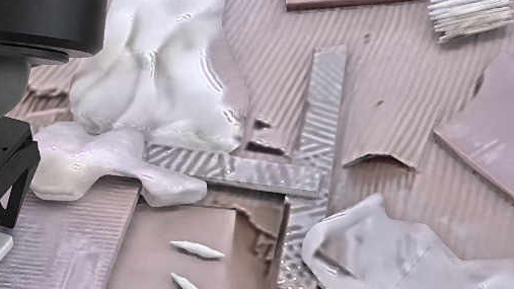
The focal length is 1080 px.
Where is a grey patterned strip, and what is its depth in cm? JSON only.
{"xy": [178, 161], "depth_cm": 93.2}
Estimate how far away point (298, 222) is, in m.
0.89
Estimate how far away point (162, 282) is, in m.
0.84
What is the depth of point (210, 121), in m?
0.96
